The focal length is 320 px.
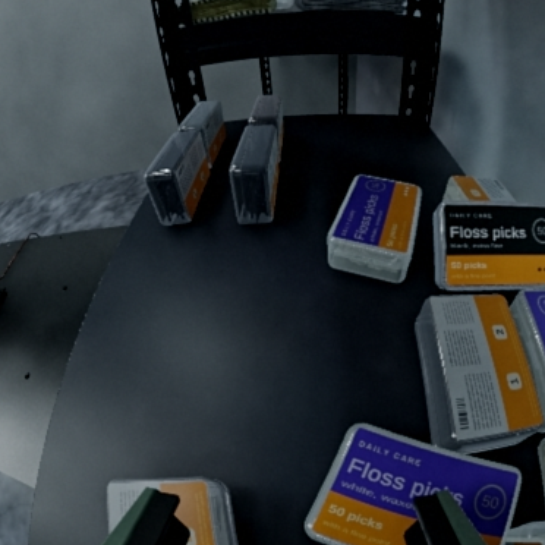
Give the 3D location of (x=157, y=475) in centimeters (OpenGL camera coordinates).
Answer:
(-6.5, -10.9, -14.6)

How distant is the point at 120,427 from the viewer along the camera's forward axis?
16.6 cm

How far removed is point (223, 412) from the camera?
168 millimetres

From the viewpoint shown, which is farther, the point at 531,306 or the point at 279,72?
the point at 279,72

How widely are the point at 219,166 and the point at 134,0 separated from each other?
1.311m

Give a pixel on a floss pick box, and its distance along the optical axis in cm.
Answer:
[372, 213], 21.9 cm

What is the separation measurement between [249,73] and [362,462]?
146.0cm

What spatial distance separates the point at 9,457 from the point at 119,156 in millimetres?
1582

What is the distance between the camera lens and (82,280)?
55.2cm

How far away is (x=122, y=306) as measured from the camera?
22.8cm

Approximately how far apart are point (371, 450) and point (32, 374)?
54.6 cm

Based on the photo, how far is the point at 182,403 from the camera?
0.174 metres

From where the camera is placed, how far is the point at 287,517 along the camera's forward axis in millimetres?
126

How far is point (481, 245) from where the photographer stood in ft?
0.552

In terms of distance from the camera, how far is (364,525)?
0.097m

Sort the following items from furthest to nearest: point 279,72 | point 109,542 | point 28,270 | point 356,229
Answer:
1. point 279,72
2. point 28,270
3. point 356,229
4. point 109,542

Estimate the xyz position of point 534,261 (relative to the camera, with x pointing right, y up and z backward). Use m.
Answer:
(0.162, 0.007, -0.156)

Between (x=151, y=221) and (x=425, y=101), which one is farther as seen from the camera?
(x=425, y=101)
